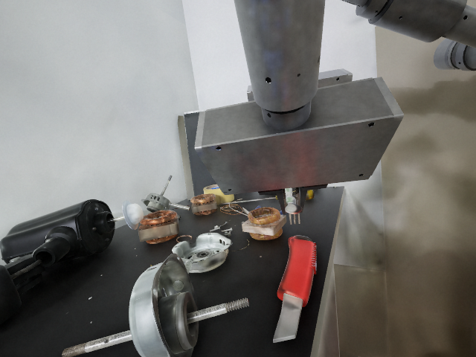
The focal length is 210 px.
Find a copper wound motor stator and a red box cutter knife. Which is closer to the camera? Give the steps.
Copper wound motor stator: pixel (255, 224), depth ≈ 39.5 cm
Red box cutter knife: pixel (300, 266), depth ≈ 27.6 cm
Compare the depths: 27.6 < 39.5
Closer to the camera: red box cutter knife
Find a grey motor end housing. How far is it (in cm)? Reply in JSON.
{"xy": [205, 259], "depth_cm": 30.6}
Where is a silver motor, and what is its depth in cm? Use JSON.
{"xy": [169, 315], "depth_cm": 18.2}
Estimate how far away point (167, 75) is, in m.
0.803
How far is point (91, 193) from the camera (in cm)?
55.5
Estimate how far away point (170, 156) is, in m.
0.799
